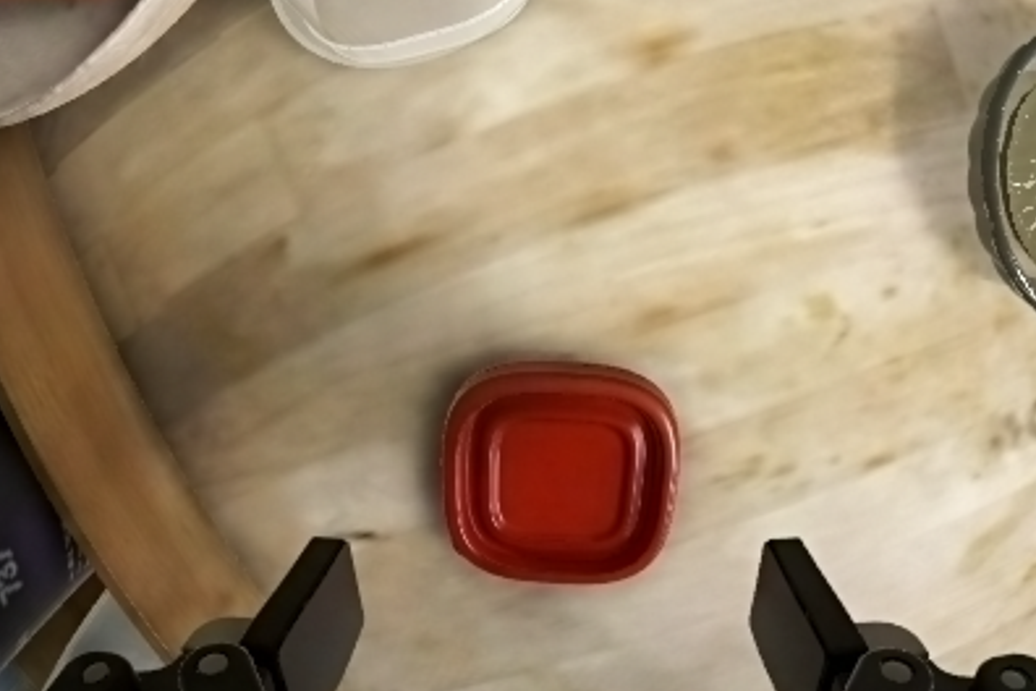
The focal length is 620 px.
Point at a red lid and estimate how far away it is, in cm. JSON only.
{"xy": [569, 435], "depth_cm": 17.2}
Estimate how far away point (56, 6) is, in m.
0.12
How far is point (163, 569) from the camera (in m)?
0.16
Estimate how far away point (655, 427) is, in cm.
16.5
